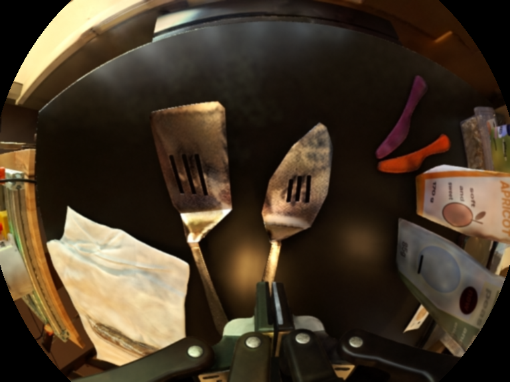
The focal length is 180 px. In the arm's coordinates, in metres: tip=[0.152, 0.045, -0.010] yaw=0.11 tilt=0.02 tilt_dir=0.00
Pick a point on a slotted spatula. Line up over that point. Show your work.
Slotted spatula: pixel (313, 147)
Where the gripper would land: (261, 241)
Gap right in the picture ≈ 0.037 m
Gap up in the picture ≈ 0.086 m
Picture right, in the arm's axes = (cos(yaw), sin(yaw)) = (cos(0.11), sin(0.11)) = (0.994, 0.110)
Picture up, in the arm's axes = (-sin(yaw), cos(yaw)) = (-0.110, 0.994)
Move = gap right × picture right + gap up × picture up = 0.037 × (0.994, 0.110) + 0.086 × (-0.110, 0.994) = (0.027, 0.090) m
Target = tip + move = (0.152, 0.045) + (0.027, 0.090) = (0.179, 0.135) m
Length of the move = √(0.027² + 0.090²) = 0.094 m
Lined up before the move (within 0.02 m)? 0.094 ≥ 0.02, so no
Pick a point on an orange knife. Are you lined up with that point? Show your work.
Orange knife: pixel (412, 160)
Where the gripper would land: (261, 241)
Gap right in the picture ≈ 0.187 m
Gap up in the picture ≈ 0.088 m
Picture right, in the arm's axes = (cos(yaw), sin(yaw)) = (cos(0.11), sin(0.11)) = (0.994, 0.110)
Picture up, in the arm's axes = (-sin(yaw), cos(yaw)) = (-0.110, 0.994)
Move = gap right × picture right + gap up × picture up = 0.187 × (0.994, 0.110) + 0.088 × (-0.110, 0.994) = (0.176, 0.108) m
Target = tip + move = (0.152, 0.045) + (0.176, 0.108) = (0.328, 0.153) m
Length of the move = √(0.176² + 0.108²) = 0.206 m
Lined up (within 0.02 m)? 0.206 ≥ 0.02, so no
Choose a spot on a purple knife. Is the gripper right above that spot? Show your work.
Purple knife: pixel (392, 142)
Where the gripper would land: (261, 241)
Gap right in the picture ≈ 0.150 m
Gap up in the picture ≈ 0.106 m
Picture right, in the arm's axes = (cos(yaw), sin(yaw)) = (cos(0.11), sin(0.11)) = (0.994, 0.110)
Picture up, in the arm's axes = (-sin(yaw), cos(yaw)) = (-0.110, 0.994)
Move = gap right × picture right + gap up × picture up = 0.150 × (0.994, 0.110) + 0.106 × (-0.110, 0.994) = (0.137, 0.122) m
Target = tip + move = (0.152, 0.045) + (0.137, 0.122) = (0.289, 0.167) m
Length of the move = √(0.137² + 0.122²) = 0.183 m
Lined up (within 0.02 m)? 0.183 ≥ 0.02, so no
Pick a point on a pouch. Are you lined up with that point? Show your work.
Pouch: pixel (431, 274)
Where the gripper would land: (261, 241)
Gap right in the picture ≈ 0.165 m
Gap up in the picture ≈ -0.025 m
Picture right, in the arm's axes = (cos(yaw), sin(yaw)) = (cos(0.11), sin(0.11)) = (0.994, 0.110)
Picture up, in the arm's axes = (-sin(yaw), cos(yaw)) = (-0.110, 0.994)
Move = gap right × picture right + gap up × picture up = 0.165 × (0.994, 0.110) + (-0.025) × (-0.110, 0.994) = (0.167, -0.007) m
Target = tip + move = (0.152, 0.045) + (0.167, -0.007) = (0.319, 0.038) m
Length of the move = √(0.167² + (-0.007)²) = 0.167 m
Lined up (within 0.02 m)? 0.167 ≥ 0.02, so no
